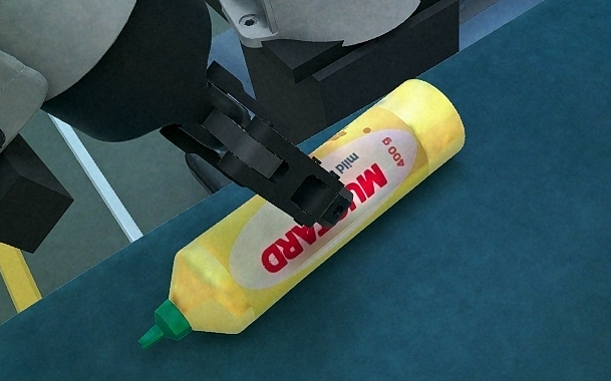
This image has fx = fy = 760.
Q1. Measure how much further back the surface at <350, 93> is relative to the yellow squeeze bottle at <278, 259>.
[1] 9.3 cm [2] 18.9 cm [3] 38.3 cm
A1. [2]

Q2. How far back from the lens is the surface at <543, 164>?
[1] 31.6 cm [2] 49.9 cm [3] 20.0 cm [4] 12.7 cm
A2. [2]

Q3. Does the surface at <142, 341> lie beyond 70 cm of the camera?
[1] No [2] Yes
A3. [1]

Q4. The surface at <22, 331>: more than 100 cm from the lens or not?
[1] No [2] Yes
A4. [1]

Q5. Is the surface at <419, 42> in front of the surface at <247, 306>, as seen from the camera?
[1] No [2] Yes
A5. [1]

